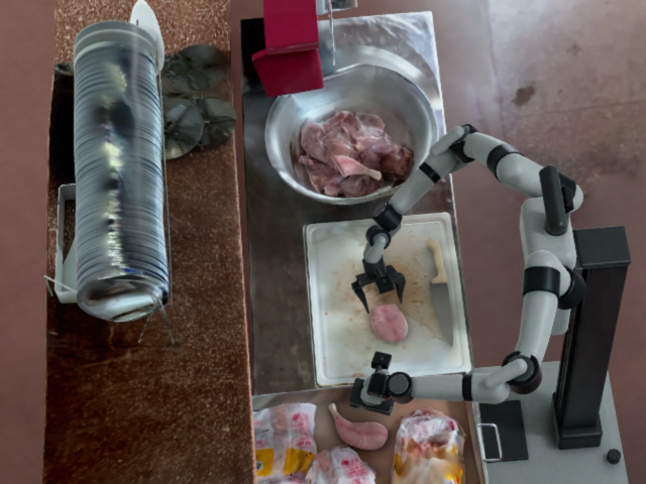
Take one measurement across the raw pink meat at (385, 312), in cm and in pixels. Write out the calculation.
Physical span ≈ 7.8 cm
Opposite edges: (370, 317), (398, 309)
Span in the image = sqrt((398 - 370)^2 + (317 - 309)^2) = 29 px
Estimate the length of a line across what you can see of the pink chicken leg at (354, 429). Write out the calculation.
Physical span ≈ 14.1 cm
Opposite edges: (335, 421), (384, 442)
Span in the image = sqrt((384 - 335)^2 + (442 - 421)^2) = 53 px
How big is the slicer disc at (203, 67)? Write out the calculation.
Physical span ≈ 16.3 cm
Opposite edges: (169, 67), (227, 67)
Span in the image = 227 - 169 = 58 px
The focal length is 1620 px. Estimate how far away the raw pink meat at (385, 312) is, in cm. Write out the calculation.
Depth = focal length * physical span / span in the image = 1620 * 7.8 / 29 = 435.7 cm
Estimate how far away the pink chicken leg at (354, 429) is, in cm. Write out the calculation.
Depth = focal length * physical span / span in the image = 1620 * 14.1 / 53 = 431.0 cm
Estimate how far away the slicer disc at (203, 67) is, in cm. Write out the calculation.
Depth = focal length * physical span / span in the image = 1620 * 16.3 / 58 = 455.3 cm
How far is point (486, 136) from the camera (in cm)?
415.5
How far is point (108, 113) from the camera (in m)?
4.08
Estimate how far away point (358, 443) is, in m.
4.15
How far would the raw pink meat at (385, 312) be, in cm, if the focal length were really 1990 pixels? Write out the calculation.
Depth = focal length * physical span / span in the image = 1990 * 7.8 / 29 = 535.2 cm
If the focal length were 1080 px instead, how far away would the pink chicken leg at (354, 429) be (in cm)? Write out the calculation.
Depth = focal length * physical span / span in the image = 1080 * 14.1 / 53 = 287.3 cm
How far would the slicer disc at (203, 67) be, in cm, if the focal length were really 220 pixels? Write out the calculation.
Depth = focal length * physical span / span in the image = 220 * 16.3 / 58 = 61.8 cm
